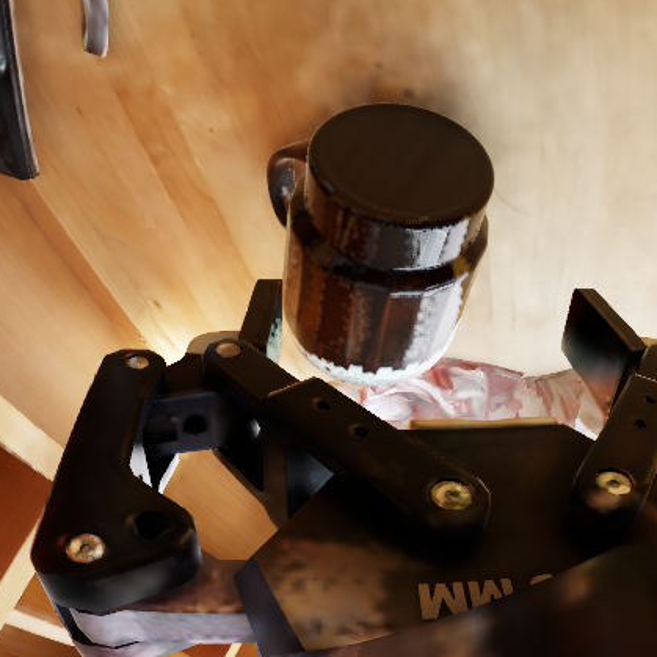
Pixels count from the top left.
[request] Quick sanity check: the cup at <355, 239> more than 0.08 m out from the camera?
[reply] Yes
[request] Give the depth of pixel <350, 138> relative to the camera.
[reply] I'd estimate 0.173 m.
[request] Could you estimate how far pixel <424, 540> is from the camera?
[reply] That's 0.074 m.
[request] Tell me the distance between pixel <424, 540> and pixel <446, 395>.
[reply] I get 0.249 m.
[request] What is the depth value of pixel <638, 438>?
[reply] Depth: 0.084 m.
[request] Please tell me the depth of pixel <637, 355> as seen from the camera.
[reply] I'd say 0.124 m.
